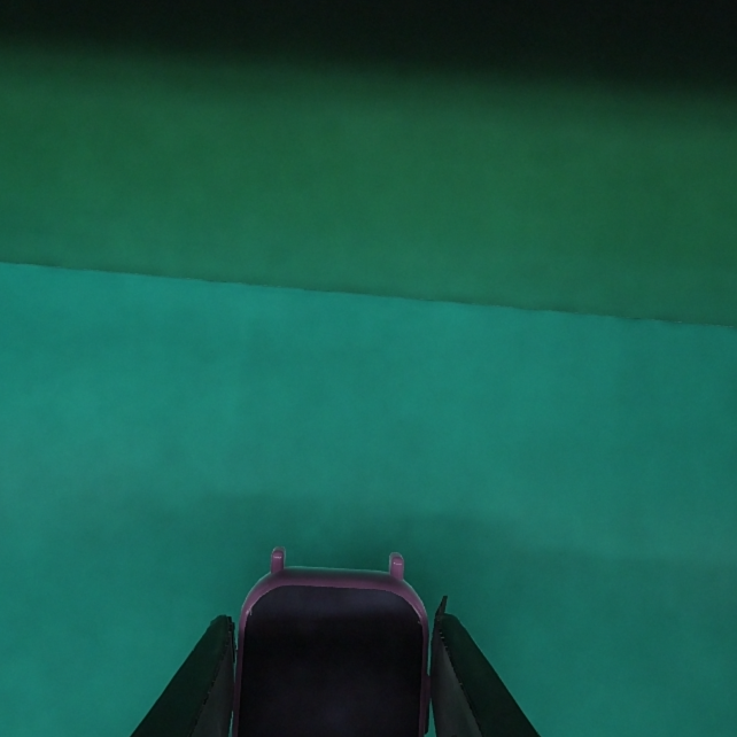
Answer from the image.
<question>What distance separates the point at (203, 665) from the camera?</question>
<answer>Approx. 2.8 inches.</answer>
<question>Where along the depth axis is the watch at (307, 653), counting from the camera?</question>
<answer>Approx. 3.2 inches.</answer>
<question>How far away from the viewer does the point at (172, 688) sit?</question>
<answer>Approx. 2.6 inches.</answer>
<question>Depth to the point at (266, 693), please.</question>
<answer>Approx. 3.2 inches.</answer>
